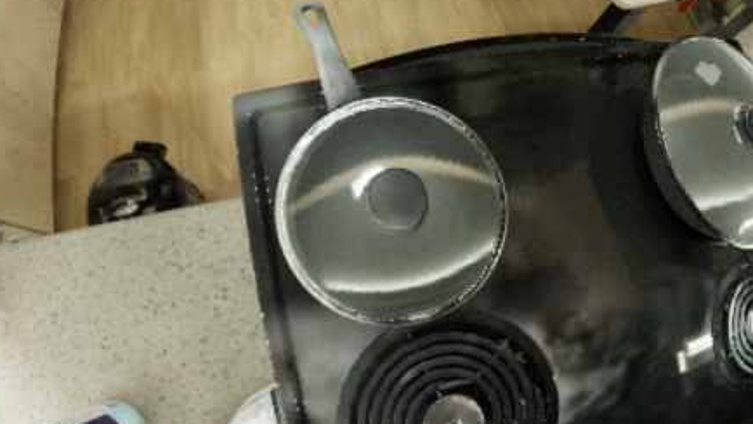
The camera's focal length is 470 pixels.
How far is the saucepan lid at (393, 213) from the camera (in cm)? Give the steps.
Physical span ≈ 18.8 cm
Edges: (310, 130), (471, 291)
Span in pixels = sqrt((471 - 310)^2 + (291 - 130)^2) = 228 px
Depth = focal length * physical span / span in pixels = 470 * 18.8 / 228 = 38.8 cm
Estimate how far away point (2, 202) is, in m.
1.000
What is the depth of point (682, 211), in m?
0.445
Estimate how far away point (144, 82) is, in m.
1.479
